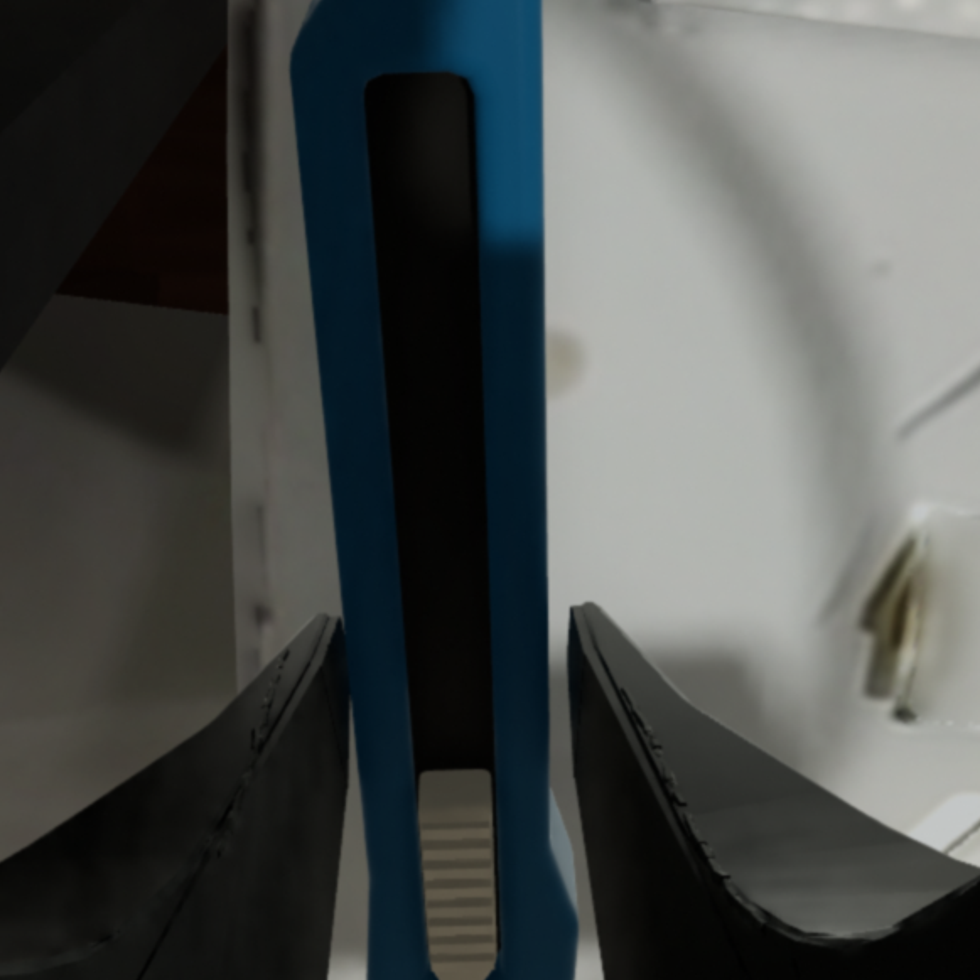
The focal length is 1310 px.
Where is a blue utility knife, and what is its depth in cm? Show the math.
Pixel: (451, 486)
Edge pixels: (329, 470), (546, 462)
Apparent span = sqrt((546 - 329)^2 + (470 - 462)^2) = 217 px
Physical span: about 2.0 cm
Distance = focal length * physical span / apparent span = 1310 * 2.0 / 217 = 12.1 cm
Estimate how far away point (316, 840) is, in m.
0.12
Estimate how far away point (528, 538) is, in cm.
12.4
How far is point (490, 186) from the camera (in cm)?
10.7
